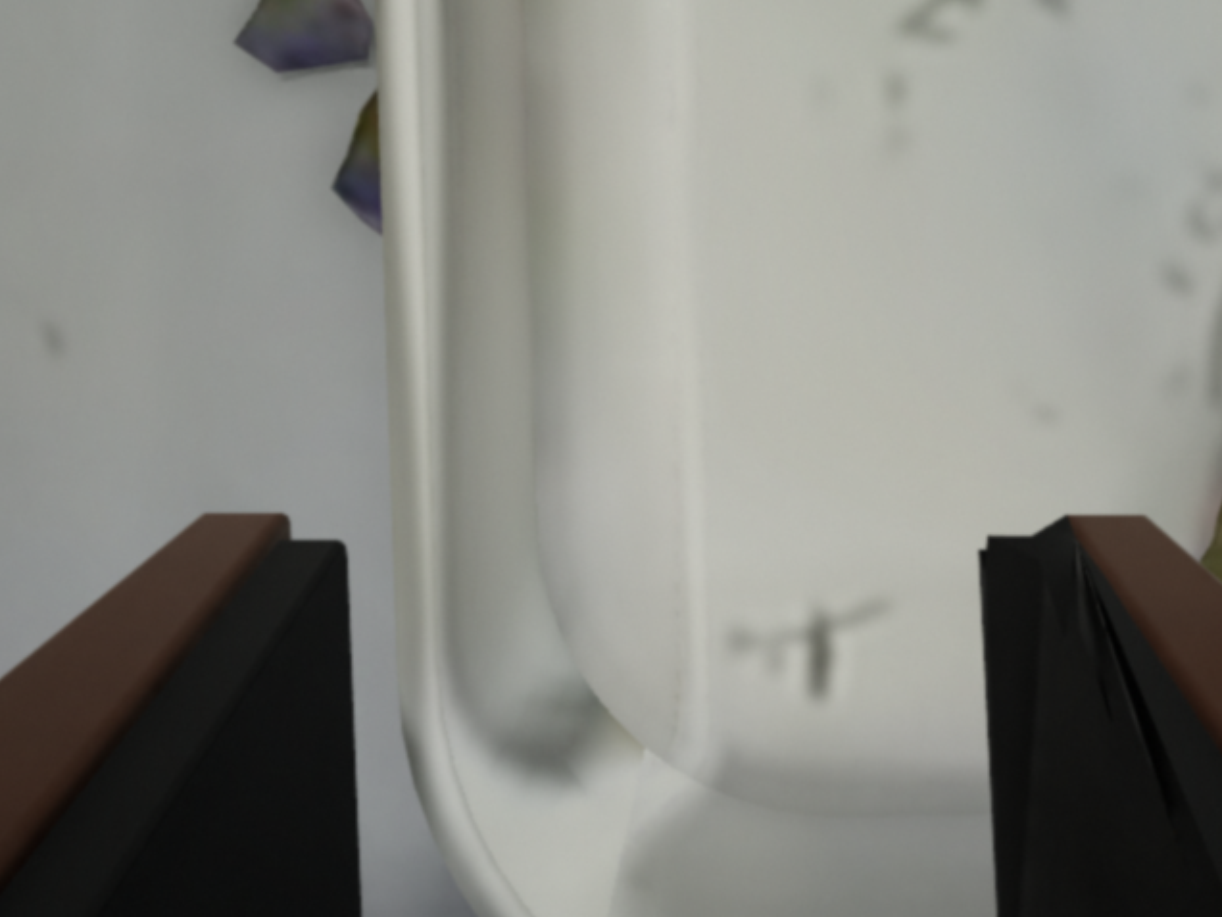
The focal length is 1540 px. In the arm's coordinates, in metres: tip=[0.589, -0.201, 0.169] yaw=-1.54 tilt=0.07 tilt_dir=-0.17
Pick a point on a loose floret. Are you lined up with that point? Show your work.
Loose floret: pixel (294, 12)
Spot straight below the gripper: (673, 356)
Offset right in the picture ≈ -0.050 m
Offset up in the picture ≈ 0.047 m
Picture right, in the arm's axes = (cos(yaw), sin(yaw)) = (cos(-1.54), sin(-1.54)) = (0.031, -1.000)
Picture up, in the arm's axes = (-sin(yaw), cos(yaw)) = (1.000, 0.031)
Move = offset right · picture right + offset up · picture up = -0.050 · (0.031, -1.000) + 0.047 · (1.000, 0.031) = (0.045, 0.051) m
Target = tip + move = (0.589, -0.201) + (0.045, 0.051) = (0.634, -0.150) m
Length of the move = √(0.045² + 0.051²) = 0.068 m
Lined up (within 0.02 m)? 0.068 ≥ 0.02, so no
